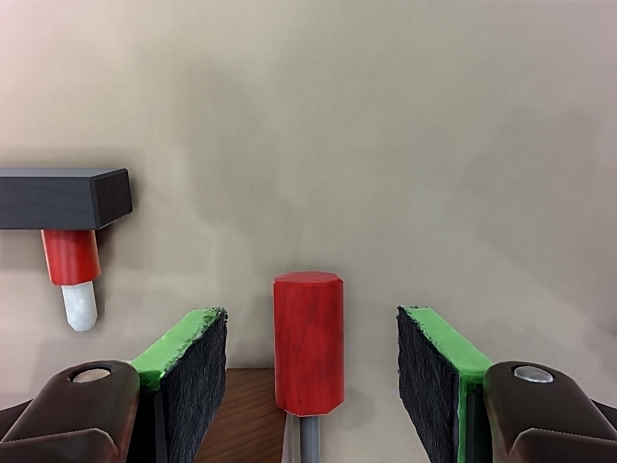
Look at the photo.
Vertical offset of the power bar w.r.t. gripper axis, end-effector frame. Measure in cm.

Offset is 3.2 cm up.

What distance is the red octagonal block from the robot's fingertips? Measure in cm.

About 1.5 cm.

Estimate how much forward motion is left before the fingertips draw even with the power bar. Measure in cm.

1.7 cm more.

How far are the gripper fingertips from the point at (441, 255)? Measure in cm.

Estimated at 6.6 cm.

Which way is the point at (381, 405) from the hand, and how far along each of the hand's axes? Measure in cm.

Head 2.6 cm right, 3.7 cm down and 4.2 cm forward.

Quick one: lateral offset from the jaws to the power bar? Measure in cm.

That's 7.1 cm left.

to point at the point at (547, 132) how must the gripper move in left right and up down
Measure in cm.

Go 8.3 cm right and 6.3 cm up.

